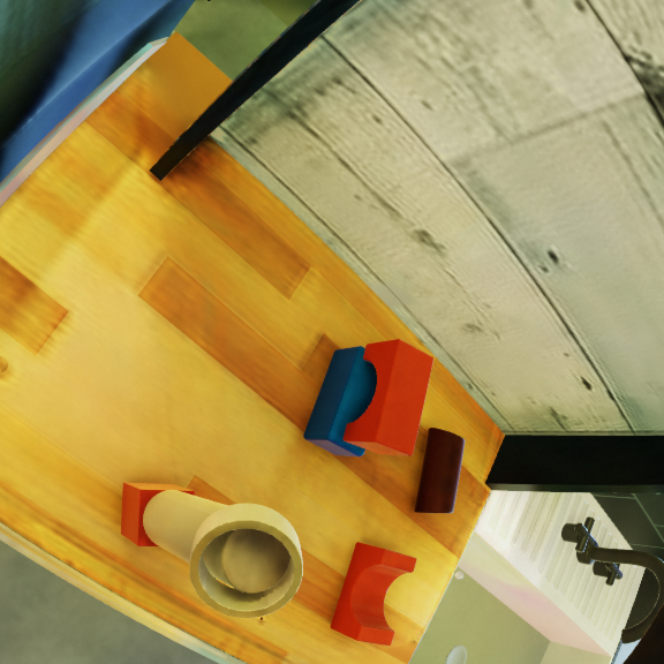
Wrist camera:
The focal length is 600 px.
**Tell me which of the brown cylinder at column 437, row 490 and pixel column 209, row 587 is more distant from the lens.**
brown cylinder at column 437, row 490

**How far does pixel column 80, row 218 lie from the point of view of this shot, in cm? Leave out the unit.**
29.5

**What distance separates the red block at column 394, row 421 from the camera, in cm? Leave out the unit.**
32.6

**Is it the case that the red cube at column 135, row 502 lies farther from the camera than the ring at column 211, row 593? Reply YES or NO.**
YES

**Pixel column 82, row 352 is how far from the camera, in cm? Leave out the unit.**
28.8

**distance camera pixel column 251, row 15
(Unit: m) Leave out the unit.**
1.048

